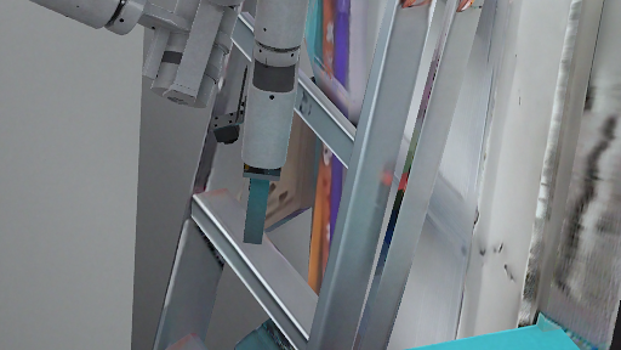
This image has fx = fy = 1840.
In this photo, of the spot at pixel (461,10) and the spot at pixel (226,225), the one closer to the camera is the spot at pixel (461,10).
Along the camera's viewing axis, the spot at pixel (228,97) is 7.4 ft out.
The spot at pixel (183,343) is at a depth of 7.8 ft.
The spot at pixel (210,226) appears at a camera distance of 7.4 ft.
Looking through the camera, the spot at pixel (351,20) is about 7.2 ft away.
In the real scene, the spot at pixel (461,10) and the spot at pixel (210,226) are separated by 1.9 ft, point to point.
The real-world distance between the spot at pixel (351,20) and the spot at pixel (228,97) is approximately 0.6 ft.
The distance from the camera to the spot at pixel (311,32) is 7.6 ft.
